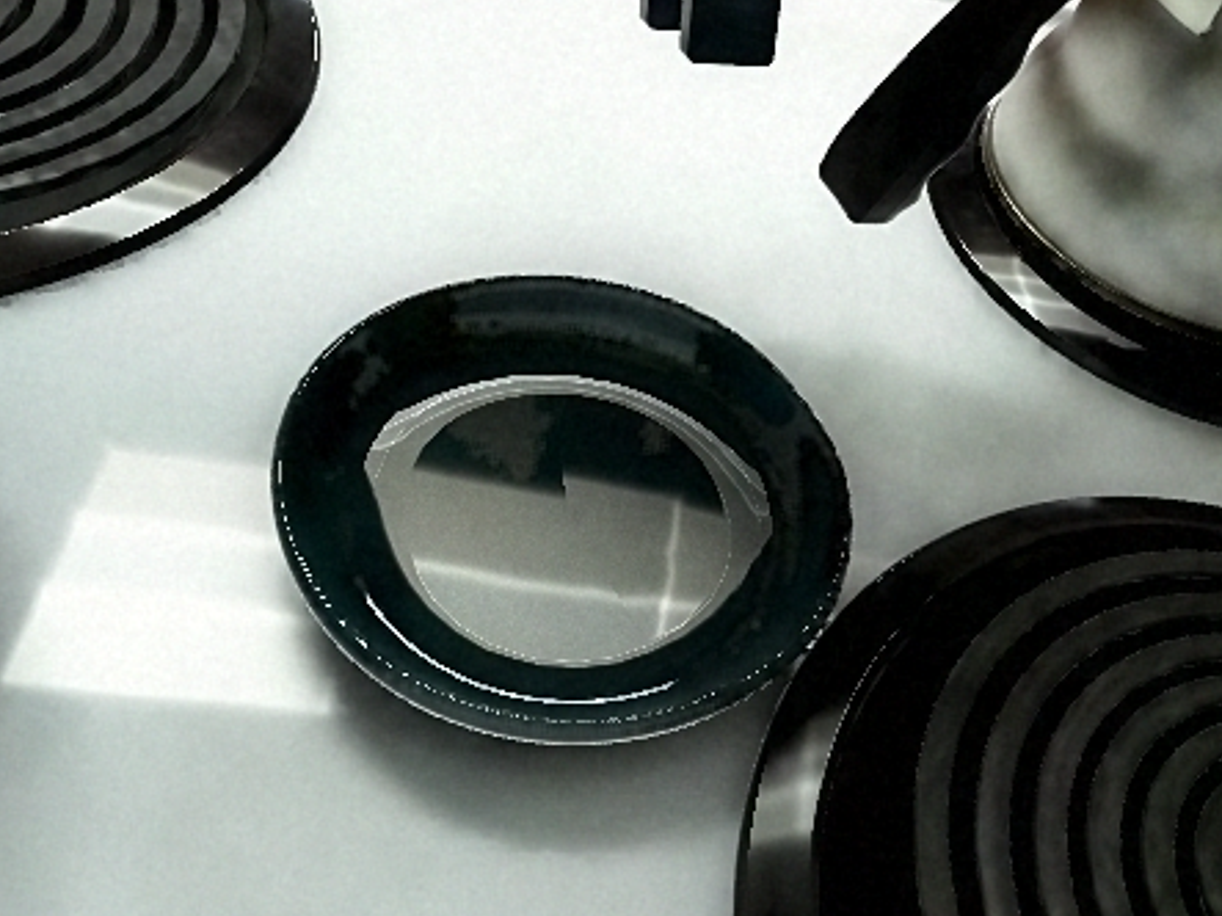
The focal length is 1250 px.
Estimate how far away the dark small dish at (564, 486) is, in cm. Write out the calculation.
Physical size ≈ 12.6 cm
Edges: (273, 509), (851, 509)
Apparent size = 851 - 273 = 578 px
Depth = focal length * physical size / apparent size = 1250 * 12.6 / 578 = 27.2 cm
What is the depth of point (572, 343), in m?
0.323
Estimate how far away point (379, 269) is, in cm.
33.8
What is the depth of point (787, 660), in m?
0.260
